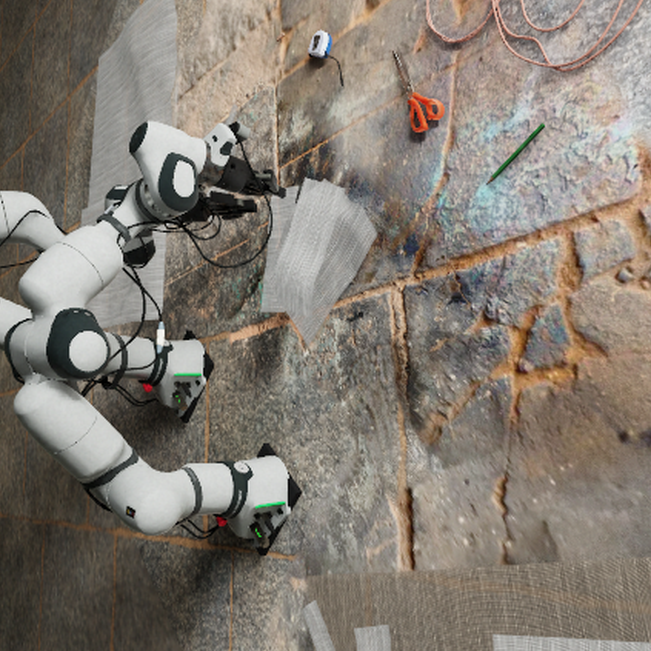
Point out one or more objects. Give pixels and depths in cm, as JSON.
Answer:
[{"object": "gray mesh sheet", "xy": [348, 243], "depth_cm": 142.6}, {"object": "orange handled scissors", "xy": [413, 94], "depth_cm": 133.0}]

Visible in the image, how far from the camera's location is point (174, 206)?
1325 millimetres

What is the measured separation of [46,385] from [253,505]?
1.667ft

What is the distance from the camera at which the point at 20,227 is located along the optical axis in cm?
146.0

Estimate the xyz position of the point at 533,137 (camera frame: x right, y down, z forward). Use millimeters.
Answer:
(352, -317, 1107)

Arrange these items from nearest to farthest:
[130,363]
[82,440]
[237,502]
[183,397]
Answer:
[82,440] < [237,502] < [130,363] < [183,397]

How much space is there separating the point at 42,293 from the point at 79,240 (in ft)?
0.381

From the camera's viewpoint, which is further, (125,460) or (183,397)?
(183,397)

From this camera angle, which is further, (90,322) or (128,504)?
(128,504)

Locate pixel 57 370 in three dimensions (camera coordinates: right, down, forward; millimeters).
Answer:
(-440, 76, 1104)

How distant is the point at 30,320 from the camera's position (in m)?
1.191

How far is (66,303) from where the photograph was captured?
1147 millimetres

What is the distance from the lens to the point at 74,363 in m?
1.099

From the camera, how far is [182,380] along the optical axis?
1785 millimetres

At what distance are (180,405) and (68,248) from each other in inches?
27.25

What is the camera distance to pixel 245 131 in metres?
1.433

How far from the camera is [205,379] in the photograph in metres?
1.794
